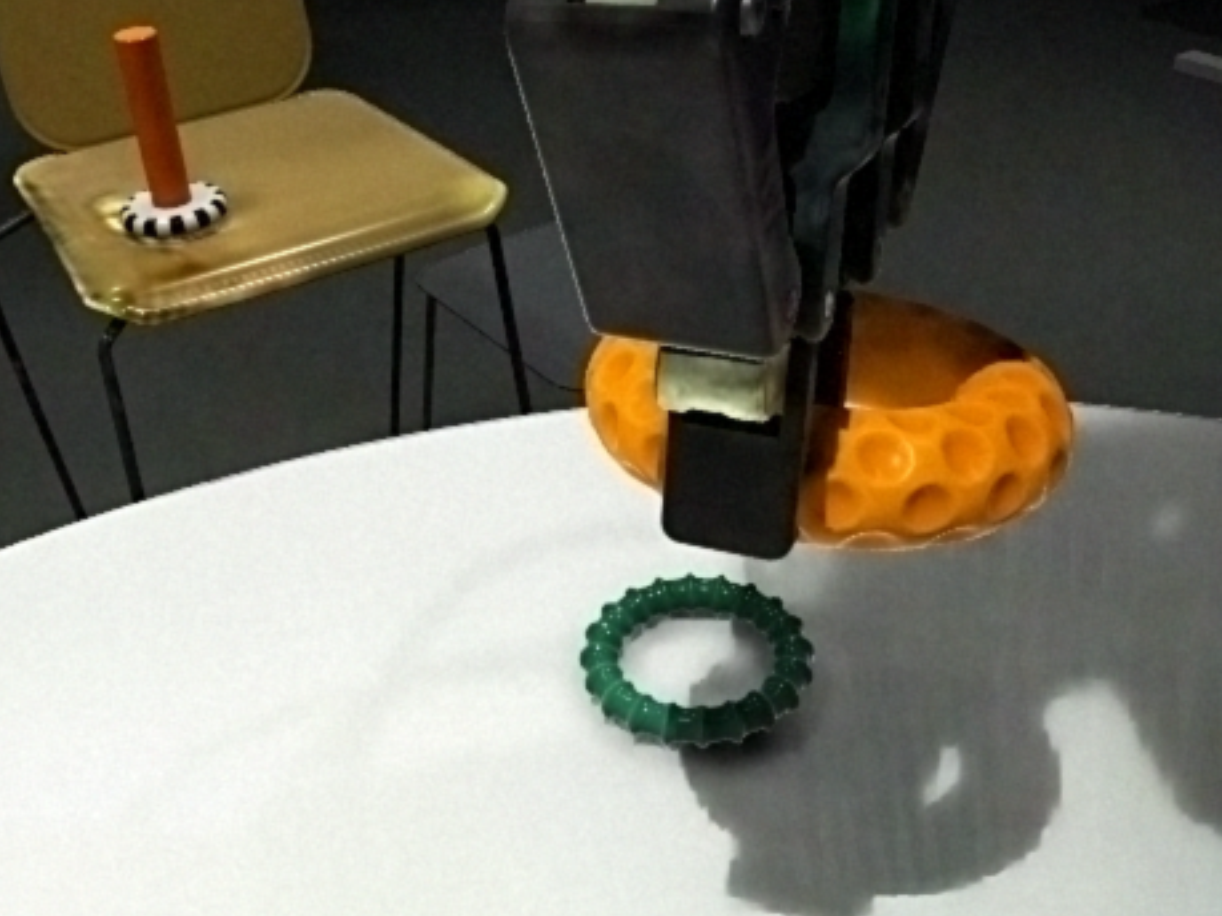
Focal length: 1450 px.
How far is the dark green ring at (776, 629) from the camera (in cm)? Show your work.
Actual size ~ 6.3 cm
Edges: (580, 650), (811, 670)
Apparent size = sqrt((811 - 580)**2 + (670 - 650)**2) = 232 px
Depth = focal length * actual size / apparent size = 1450 * 6.3 / 232 = 39.4 cm
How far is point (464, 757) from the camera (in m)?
0.38
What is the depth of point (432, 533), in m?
0.47
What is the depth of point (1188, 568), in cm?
42.4
